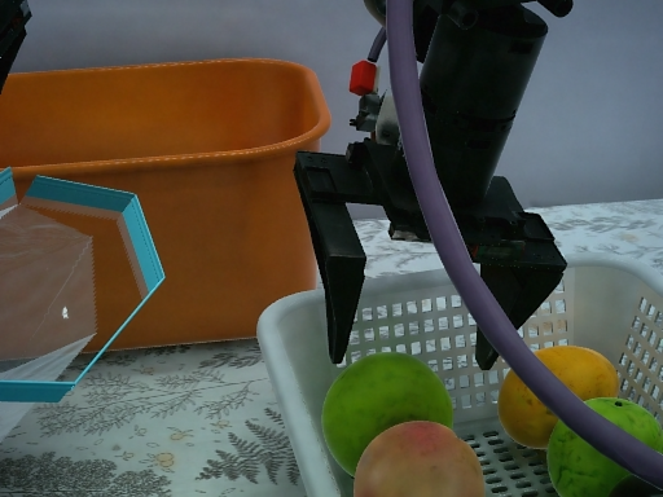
Depth check: which is nearer the camera, pixel column 215, row 390 or the clear zip top bag at column 55, row 313? Tell me briefly.
Pretty sure it's the clear zip top bag at column 55, row 313.
How far away does pixel column 549, row 366 sit from the point where this was shot? Tell me briefly.
Looks like 658 mm.
What distance is pixel column 412, row 237 from the camera at? Tell me briefly.
Roughly 577 mm from the viewpoint.
Determine the distance from pixel column 215, row 390 to the clear zip top bag at column 55, row 313. Tell me briefly.
roughly 169 mm
